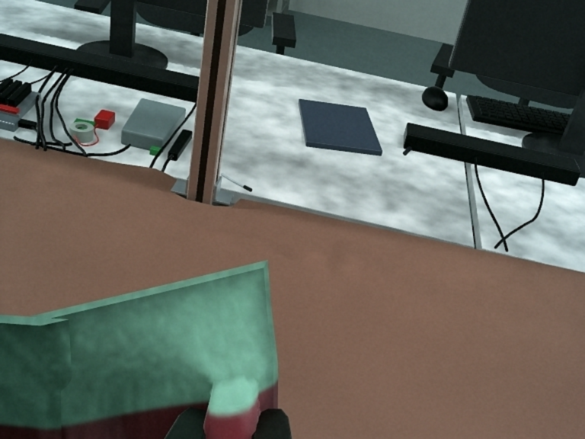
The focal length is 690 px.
### How much is the distance from pixel (557,373) to pixel (184,254) (cm)?
51.1

### Estimate the distance between the camera and pixel (557,373). I need it in cm.
87.6

### Compute the depth of pixel (184,254) in camera coordinates. I need it in cm.
95.5

### Which is nearer to us in this shot, pixel (234,213) or pixel (247,400)?
pixel (247,400)

